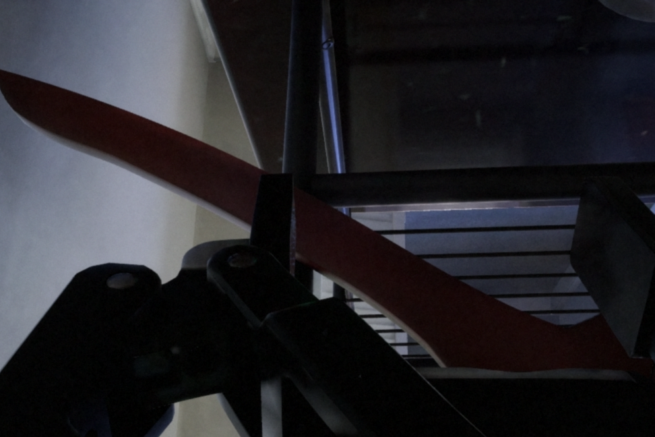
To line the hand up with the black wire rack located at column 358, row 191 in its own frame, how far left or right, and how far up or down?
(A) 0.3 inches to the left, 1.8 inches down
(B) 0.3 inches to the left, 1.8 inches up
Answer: (A)
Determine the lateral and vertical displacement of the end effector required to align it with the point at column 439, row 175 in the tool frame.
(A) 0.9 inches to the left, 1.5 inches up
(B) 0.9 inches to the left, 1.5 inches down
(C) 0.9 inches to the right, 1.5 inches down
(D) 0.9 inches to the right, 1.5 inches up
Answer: (C)
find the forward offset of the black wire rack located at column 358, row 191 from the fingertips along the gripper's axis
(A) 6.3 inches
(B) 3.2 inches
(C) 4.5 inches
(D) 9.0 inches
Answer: (C)
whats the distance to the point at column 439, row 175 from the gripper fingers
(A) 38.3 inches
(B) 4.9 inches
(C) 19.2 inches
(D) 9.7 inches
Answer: (B)
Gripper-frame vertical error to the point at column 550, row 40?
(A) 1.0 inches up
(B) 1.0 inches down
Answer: (B)
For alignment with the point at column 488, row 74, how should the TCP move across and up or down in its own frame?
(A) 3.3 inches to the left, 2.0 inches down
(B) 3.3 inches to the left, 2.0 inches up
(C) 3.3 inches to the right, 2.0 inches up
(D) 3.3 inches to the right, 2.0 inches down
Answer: (D)
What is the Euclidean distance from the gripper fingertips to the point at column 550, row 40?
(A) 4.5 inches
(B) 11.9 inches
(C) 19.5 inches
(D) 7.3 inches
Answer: (B)
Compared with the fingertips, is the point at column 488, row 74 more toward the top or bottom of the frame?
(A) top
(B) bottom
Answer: (A)
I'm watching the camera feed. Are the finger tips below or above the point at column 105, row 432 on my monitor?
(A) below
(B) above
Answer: (B)
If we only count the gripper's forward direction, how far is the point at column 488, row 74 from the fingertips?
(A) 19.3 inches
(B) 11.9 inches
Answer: (B)
